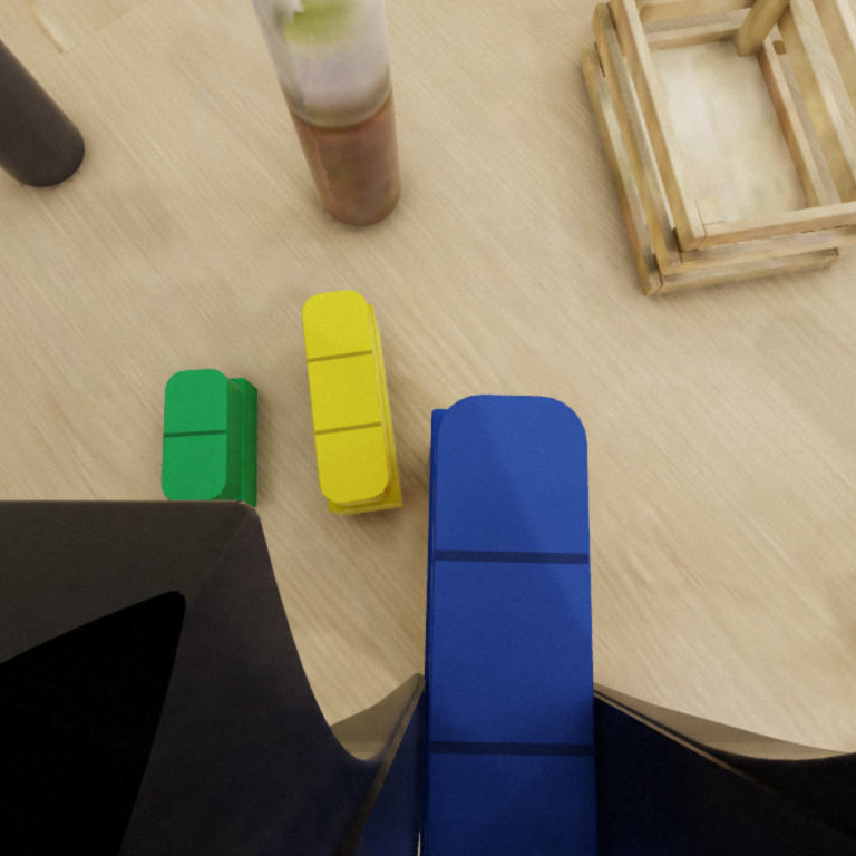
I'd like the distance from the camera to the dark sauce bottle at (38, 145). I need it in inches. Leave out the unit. 11.2
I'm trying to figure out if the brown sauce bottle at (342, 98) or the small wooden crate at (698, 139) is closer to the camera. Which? brown sauce bottle
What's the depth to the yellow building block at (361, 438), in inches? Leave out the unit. 8.8
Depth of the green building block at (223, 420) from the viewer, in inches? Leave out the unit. 9.5
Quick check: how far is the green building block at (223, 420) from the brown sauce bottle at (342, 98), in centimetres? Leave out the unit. 14.4
